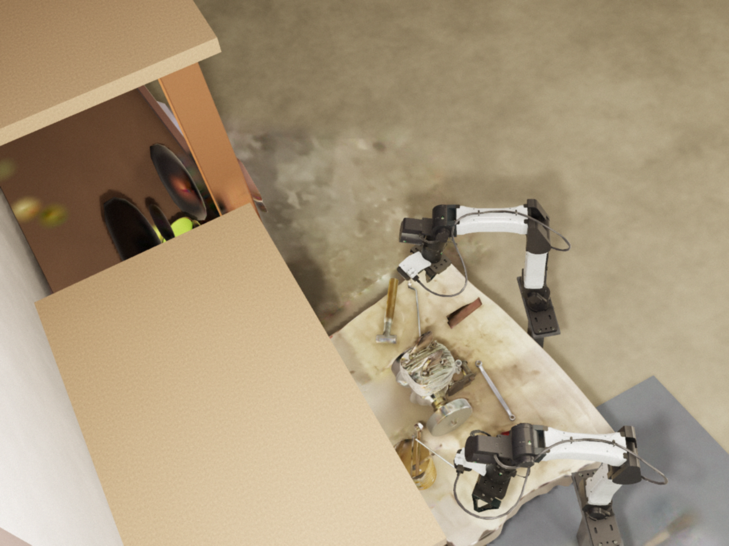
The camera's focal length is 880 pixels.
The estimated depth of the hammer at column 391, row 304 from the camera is 263 cm.
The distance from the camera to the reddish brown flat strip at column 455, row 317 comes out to 259 cm.
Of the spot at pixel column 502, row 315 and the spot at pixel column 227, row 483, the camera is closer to the spot at pixel column 227, row 483.
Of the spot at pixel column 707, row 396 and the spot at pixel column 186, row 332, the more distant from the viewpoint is the spot at pixel column 707, row 396.
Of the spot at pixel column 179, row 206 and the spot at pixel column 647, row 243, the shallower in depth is the spot at pixel column 179, row 206.
